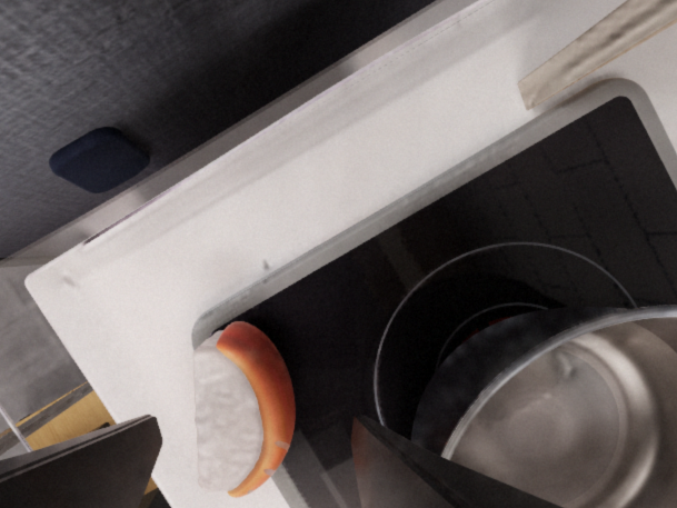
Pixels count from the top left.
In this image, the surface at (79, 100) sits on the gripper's left.
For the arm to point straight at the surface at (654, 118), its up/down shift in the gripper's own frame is 7.3 cm up.
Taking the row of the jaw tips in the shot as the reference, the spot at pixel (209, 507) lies below it.
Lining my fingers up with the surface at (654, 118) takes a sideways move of 14.3 cm right.
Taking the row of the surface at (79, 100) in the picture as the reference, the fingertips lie below it.
